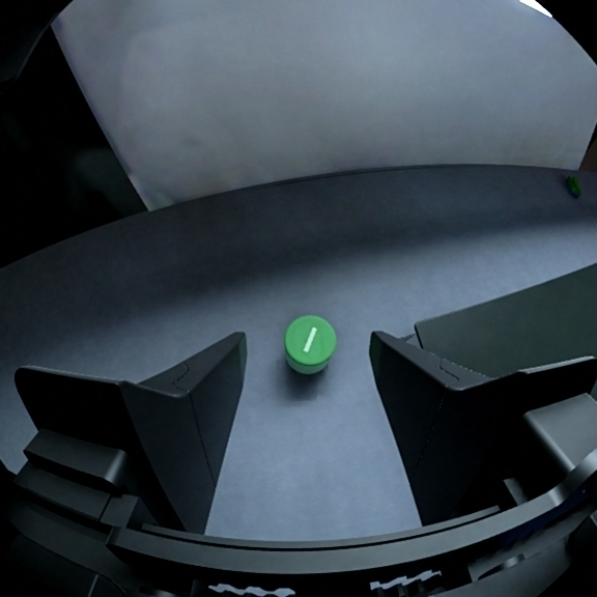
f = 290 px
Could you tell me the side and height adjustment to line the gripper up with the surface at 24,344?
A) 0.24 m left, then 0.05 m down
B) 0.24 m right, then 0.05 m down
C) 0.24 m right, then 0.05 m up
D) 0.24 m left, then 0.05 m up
A
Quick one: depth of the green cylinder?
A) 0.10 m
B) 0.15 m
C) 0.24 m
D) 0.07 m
B
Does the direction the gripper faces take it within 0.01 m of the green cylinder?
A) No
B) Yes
A
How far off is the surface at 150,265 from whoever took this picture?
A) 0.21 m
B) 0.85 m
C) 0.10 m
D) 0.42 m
A
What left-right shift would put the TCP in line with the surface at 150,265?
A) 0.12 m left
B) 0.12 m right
A
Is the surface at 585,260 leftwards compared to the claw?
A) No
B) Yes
A
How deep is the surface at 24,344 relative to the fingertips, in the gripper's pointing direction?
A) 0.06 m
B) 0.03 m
A
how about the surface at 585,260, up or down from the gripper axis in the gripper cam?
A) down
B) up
B
